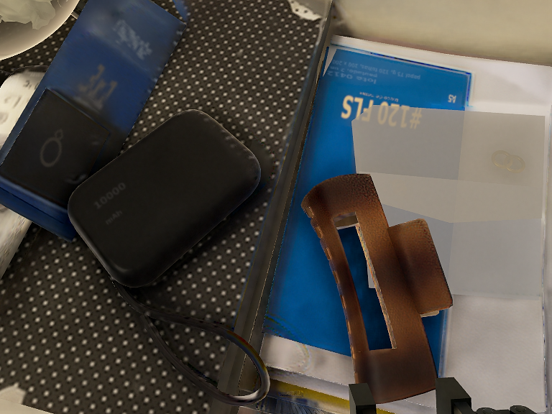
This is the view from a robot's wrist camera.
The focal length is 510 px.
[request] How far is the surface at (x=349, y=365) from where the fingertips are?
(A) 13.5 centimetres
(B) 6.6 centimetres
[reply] (B)
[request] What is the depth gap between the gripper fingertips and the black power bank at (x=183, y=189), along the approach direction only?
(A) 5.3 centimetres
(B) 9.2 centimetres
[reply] (A)
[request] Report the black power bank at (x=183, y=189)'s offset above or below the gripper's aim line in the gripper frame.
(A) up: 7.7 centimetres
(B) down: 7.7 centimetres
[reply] (A)
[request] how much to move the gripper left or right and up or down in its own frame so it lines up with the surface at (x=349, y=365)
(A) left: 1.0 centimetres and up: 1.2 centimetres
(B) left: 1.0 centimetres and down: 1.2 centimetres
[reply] (B)
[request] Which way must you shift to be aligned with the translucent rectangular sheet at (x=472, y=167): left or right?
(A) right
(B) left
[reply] (A)
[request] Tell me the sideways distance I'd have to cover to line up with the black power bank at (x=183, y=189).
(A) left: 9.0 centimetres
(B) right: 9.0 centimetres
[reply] (A)
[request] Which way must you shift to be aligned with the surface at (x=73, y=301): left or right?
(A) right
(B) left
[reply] (B)
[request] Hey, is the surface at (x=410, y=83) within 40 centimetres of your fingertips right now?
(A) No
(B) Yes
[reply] (B)
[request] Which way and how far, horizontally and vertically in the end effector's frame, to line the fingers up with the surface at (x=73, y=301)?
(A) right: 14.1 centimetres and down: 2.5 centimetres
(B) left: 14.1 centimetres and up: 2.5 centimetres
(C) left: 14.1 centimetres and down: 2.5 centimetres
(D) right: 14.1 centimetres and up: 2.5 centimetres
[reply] (B)
